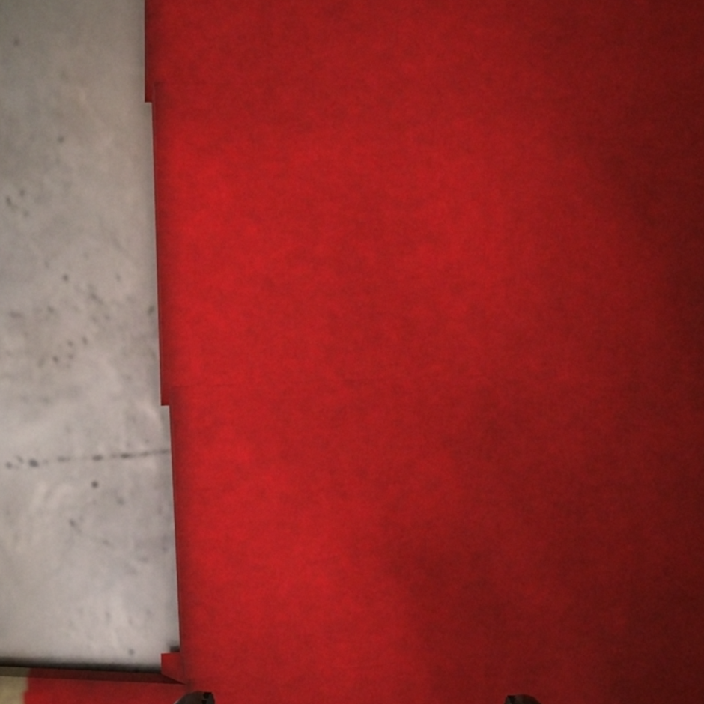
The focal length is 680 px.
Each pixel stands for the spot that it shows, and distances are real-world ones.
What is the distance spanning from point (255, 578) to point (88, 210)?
3.75 inches

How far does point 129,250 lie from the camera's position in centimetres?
16.1

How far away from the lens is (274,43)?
158 mm

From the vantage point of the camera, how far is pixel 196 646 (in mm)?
160

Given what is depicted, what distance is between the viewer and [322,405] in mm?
161

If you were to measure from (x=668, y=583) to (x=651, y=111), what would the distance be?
0.380ft

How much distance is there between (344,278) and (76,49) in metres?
0.083

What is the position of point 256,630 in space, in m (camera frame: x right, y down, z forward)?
(-0.023, 0.066, 0.161)

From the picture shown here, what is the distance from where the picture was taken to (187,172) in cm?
15.7

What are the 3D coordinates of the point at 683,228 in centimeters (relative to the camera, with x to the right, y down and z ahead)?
(8.1, -3.0, 16.7)

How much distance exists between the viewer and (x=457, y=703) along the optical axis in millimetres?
166

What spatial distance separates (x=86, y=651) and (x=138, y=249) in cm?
9.7

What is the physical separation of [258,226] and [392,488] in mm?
70

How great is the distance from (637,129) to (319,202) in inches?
3.12

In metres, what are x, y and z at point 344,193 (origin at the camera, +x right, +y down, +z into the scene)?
(-0.002, -0.037, 0.160)

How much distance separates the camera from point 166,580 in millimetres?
164

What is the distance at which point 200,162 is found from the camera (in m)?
0.157

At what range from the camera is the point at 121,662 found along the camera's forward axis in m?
0.164
